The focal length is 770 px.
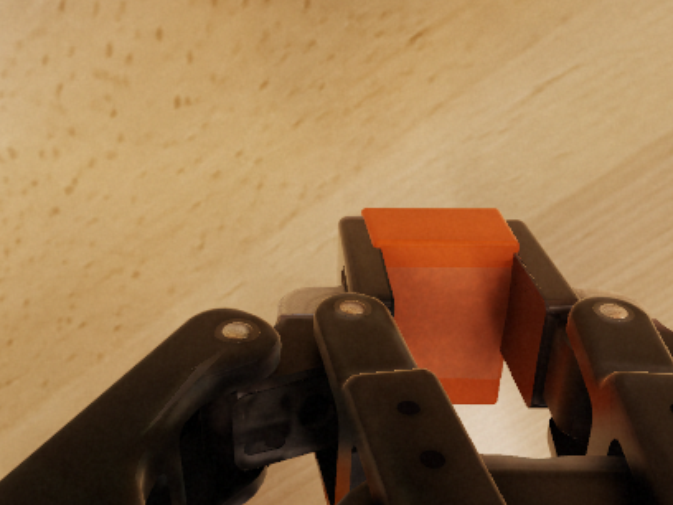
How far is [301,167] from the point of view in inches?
8.27

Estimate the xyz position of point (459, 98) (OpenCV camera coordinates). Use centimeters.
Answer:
(3.2, -4.0, 20.5)

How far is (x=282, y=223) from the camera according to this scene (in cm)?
21.7

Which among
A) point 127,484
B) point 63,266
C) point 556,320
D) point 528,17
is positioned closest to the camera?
point 127,484

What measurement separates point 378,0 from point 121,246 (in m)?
0.097

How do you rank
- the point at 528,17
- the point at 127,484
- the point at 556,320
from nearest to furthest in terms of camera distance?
1. the point at 127,484
2. the point at 556,320
3. the point at 528,17

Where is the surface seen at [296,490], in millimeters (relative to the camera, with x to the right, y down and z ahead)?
(-14, 80, 259)

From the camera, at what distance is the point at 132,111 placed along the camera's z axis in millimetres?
200

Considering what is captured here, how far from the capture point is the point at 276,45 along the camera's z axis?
19.5cm

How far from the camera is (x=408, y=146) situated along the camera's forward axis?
0.209m

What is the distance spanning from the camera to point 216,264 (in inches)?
8.71

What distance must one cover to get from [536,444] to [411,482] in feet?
0.620

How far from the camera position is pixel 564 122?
0.210m

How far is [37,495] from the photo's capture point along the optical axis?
0.258 ft

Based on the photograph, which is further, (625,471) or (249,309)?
(249,309)

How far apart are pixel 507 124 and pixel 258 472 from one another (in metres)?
0.126

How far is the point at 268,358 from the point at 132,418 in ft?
0.076

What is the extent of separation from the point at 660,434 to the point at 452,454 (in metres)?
0.024

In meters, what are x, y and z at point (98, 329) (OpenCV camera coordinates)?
(-0.072, 0.023, 0.228)

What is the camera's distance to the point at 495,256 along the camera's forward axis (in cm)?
14.8

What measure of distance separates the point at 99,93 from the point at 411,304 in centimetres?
10.3

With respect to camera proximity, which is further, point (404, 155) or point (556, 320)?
point (404, 155)
